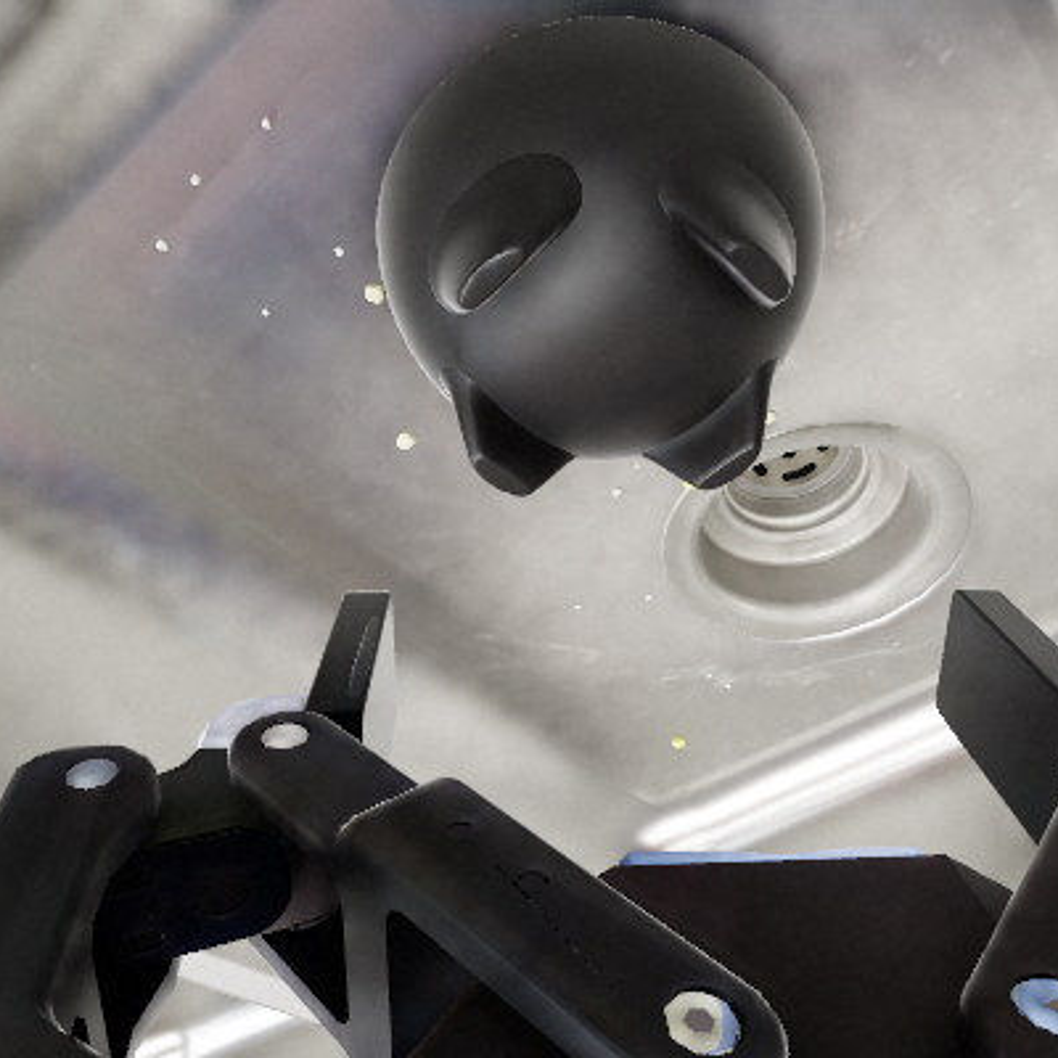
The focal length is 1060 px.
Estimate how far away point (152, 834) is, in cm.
10.5
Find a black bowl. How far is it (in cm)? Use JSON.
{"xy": [689, 189], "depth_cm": 23.3}
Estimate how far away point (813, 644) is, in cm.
43.1
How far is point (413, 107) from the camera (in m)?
0.265
